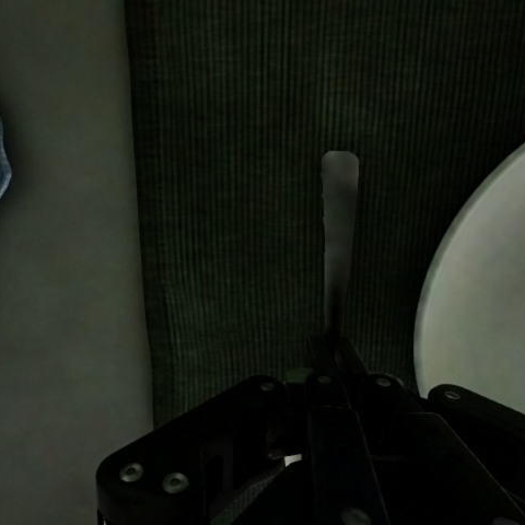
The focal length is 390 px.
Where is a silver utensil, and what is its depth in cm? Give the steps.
Location: (346, 170)
Opposite edges: (339, 150), (339, 340)
Apparent span = 340 - 150 = 190 px
Actual span ≈ 7.6 cm
Depth = focal length · actual span / apparent span = 390 · 7.6 / 190 = 15.6 cm
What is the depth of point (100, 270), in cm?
18.8
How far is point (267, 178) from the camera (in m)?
0.18
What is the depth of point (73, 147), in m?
0.17
